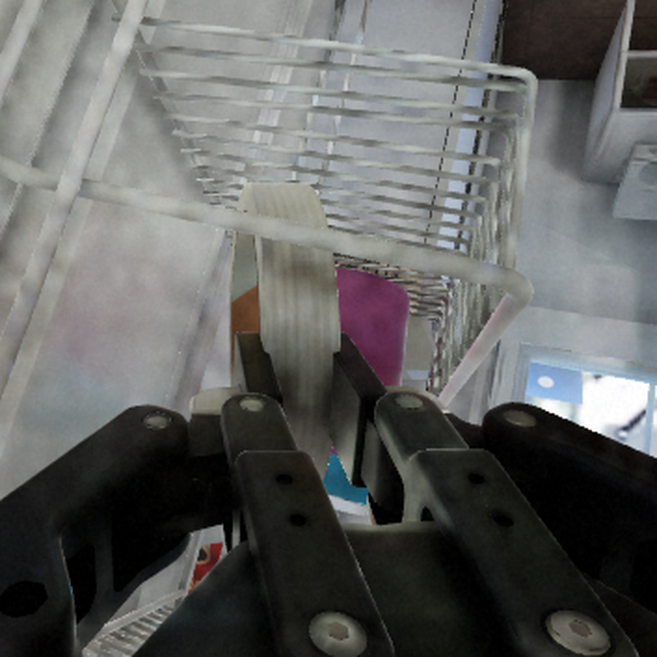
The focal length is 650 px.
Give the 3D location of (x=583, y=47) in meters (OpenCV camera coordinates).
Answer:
(0.582, -0.684, 1.659)

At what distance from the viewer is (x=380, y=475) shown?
5.31 inches

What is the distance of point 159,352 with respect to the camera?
29.2 cm

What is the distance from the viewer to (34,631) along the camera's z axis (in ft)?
0.23

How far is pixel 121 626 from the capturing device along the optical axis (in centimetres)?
29.1

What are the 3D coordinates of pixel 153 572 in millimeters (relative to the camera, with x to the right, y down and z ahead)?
(-33, 43, 117)

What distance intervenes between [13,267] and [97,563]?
106mm

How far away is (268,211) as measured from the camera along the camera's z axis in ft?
0.55

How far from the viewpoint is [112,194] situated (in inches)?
5.28

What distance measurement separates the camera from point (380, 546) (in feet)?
0.32

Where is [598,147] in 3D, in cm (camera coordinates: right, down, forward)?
(56.6, -41.0, 156.0)

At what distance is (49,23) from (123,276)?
0.10m

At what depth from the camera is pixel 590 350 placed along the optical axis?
1.59 metres

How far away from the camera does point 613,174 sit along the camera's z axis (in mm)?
1656

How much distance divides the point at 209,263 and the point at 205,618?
29.0cm
